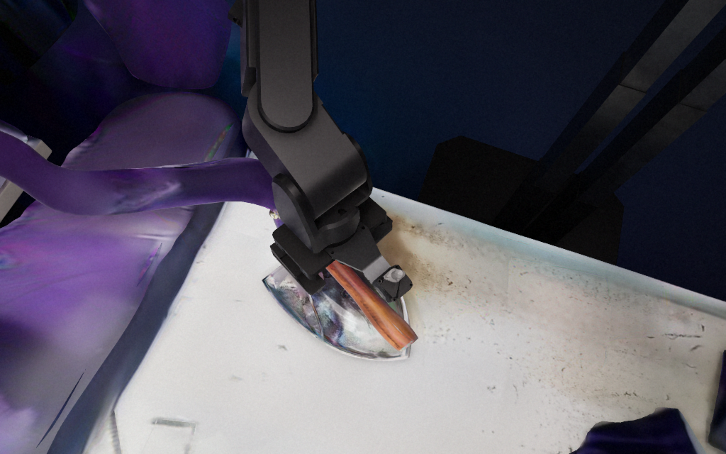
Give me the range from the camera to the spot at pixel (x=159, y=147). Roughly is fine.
75 cm

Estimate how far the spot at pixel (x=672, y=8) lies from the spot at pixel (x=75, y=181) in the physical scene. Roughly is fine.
79 cm

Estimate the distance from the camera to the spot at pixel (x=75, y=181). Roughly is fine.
51 cm

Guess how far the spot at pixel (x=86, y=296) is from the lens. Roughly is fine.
61 cm

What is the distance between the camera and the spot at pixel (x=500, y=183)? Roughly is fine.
143 cm

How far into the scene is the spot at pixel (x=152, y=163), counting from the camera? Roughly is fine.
73 cm

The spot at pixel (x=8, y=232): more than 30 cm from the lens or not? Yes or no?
Yes

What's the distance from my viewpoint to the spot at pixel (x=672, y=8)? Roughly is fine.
63 cm

